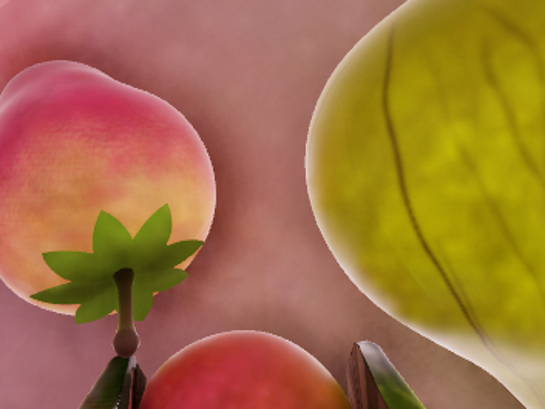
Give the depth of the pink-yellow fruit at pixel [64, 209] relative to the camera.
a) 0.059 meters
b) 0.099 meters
b
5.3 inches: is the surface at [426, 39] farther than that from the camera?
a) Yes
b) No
b
